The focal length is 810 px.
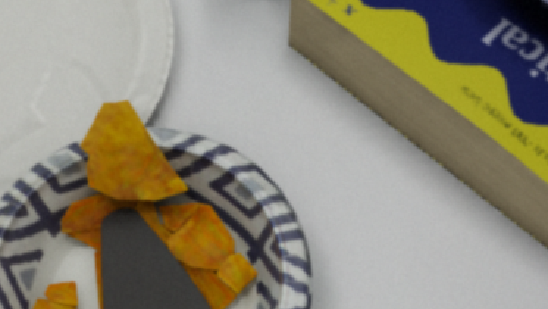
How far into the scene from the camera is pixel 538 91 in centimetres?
38.3

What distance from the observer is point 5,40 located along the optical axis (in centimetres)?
44.8

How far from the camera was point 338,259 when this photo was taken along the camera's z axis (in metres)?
0.389

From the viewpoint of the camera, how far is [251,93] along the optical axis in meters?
0.436

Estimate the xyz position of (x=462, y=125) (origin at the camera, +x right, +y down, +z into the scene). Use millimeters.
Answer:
(87, -13, 382)

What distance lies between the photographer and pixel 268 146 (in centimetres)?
42.0

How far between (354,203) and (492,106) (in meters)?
0.080

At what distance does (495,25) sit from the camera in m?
0.401

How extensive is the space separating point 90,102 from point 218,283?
0.415 ft

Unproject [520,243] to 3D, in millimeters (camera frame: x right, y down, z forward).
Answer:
(119, 43, 396)

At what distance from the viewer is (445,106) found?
1.251ft

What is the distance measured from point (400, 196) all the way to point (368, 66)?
0.218 ft

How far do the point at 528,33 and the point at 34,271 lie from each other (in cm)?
26.2

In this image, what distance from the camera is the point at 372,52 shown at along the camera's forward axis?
1.301 feet

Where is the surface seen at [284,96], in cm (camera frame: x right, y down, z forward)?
(0.5, -3.1, 43.5)

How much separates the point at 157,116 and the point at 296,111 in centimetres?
7.3

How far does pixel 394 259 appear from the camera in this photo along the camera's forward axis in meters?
0.390
